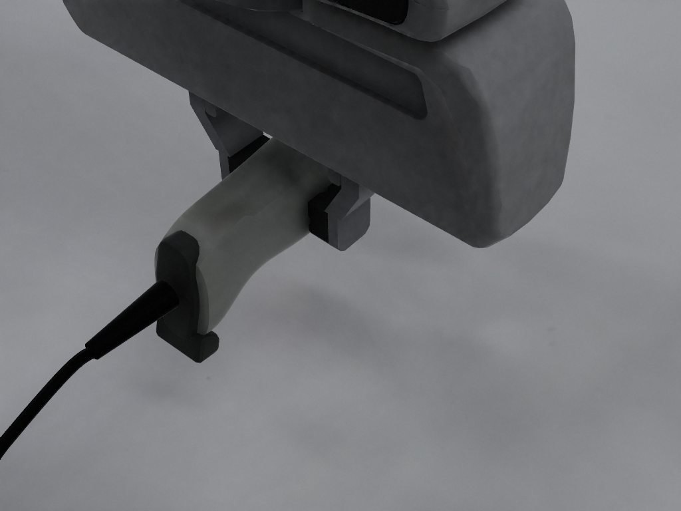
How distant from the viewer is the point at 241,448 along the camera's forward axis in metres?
0.458

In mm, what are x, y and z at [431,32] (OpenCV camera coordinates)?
(23, -56, 289)

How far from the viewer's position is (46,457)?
17.74 inches

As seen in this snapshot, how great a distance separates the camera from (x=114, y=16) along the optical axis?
41.0cm

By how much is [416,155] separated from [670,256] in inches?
10.25

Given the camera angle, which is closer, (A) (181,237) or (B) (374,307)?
(A) (181,237)

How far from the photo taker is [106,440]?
1.504 feet

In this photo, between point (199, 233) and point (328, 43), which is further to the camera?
point (199, 233)

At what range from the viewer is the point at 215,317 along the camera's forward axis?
1.314 ft

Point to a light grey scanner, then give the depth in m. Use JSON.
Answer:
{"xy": [195, 292], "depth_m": 0.391}

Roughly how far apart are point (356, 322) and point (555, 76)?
0.213m

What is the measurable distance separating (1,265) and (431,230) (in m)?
0.204

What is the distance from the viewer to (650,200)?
1.947 feet

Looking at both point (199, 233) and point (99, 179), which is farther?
point (99, 179)

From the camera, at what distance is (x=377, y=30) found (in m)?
0.309

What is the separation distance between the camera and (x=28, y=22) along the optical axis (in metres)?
0.705

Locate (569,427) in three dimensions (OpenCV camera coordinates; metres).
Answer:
(0.094, 0.070, 0.474)

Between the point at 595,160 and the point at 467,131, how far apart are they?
323mm
